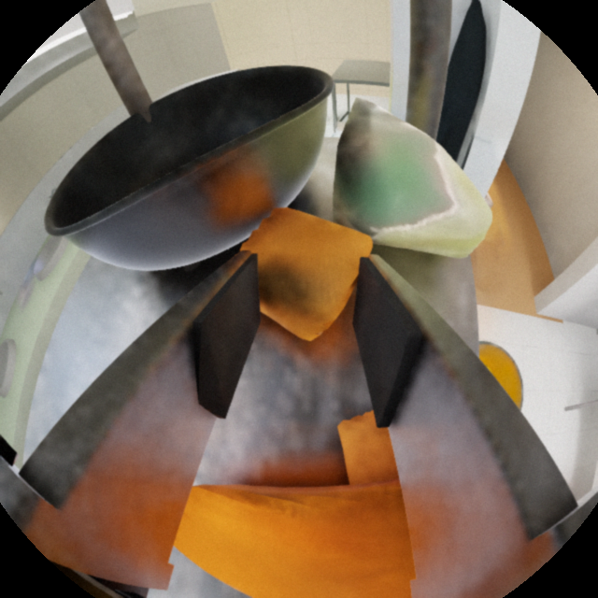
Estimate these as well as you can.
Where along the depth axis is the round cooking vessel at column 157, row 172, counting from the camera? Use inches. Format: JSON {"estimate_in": 7.4}
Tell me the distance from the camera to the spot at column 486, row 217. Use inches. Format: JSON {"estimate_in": 2.8}
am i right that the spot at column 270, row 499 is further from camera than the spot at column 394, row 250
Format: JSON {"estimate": false}
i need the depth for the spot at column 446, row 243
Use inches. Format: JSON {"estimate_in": 3.4}
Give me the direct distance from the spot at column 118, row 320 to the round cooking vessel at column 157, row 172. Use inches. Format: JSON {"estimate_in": 5.8}
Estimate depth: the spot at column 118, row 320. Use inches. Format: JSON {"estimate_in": 5.2}
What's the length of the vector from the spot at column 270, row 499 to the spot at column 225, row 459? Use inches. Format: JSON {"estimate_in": 1.6}
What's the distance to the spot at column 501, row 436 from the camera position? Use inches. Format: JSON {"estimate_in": 0.7}
